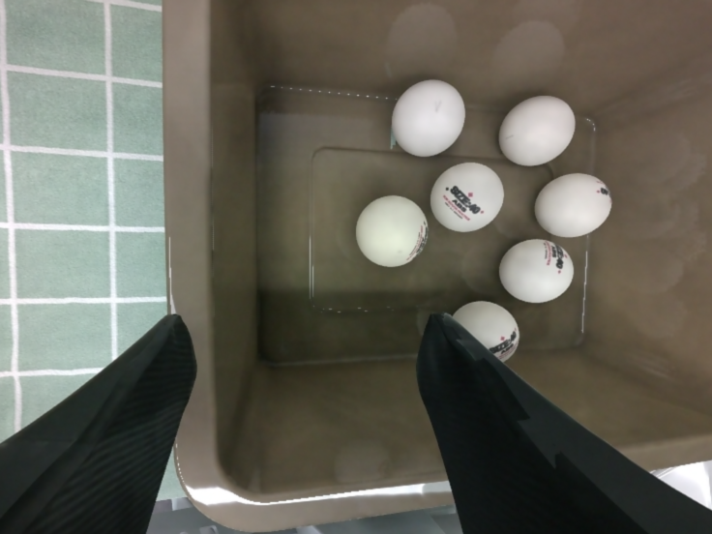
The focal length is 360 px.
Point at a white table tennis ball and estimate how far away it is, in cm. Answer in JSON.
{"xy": [428, 109], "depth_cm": 18.7}
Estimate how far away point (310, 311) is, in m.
0.220
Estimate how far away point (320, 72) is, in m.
0.197
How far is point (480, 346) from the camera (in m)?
0.078
